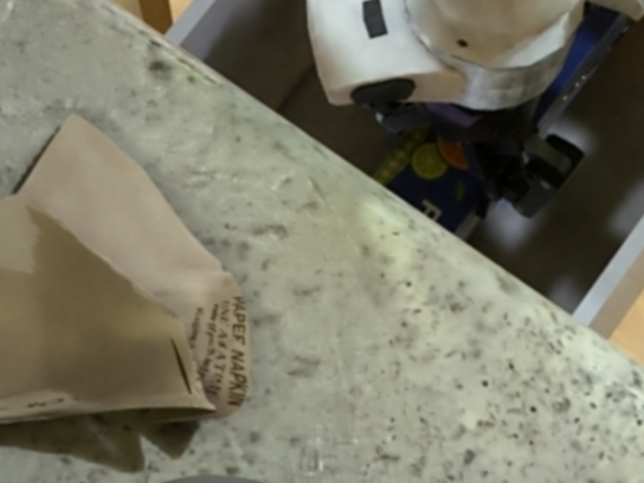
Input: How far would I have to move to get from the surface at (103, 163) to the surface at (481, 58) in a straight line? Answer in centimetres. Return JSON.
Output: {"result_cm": 24.9}
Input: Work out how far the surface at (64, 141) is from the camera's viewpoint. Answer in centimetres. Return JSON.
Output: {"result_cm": 83.0}
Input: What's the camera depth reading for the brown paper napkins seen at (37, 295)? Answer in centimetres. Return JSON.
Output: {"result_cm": 78.5}
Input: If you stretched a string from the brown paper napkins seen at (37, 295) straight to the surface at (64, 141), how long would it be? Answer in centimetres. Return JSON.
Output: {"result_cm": 7.4}
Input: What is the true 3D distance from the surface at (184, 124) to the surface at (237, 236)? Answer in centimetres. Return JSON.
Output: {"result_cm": 5.1}
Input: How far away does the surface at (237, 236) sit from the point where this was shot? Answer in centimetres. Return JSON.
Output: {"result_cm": 83.1}
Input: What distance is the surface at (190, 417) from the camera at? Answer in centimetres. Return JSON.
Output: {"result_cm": 78.9}
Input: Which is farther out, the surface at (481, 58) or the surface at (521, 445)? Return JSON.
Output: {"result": "surface at (481, 58)"}
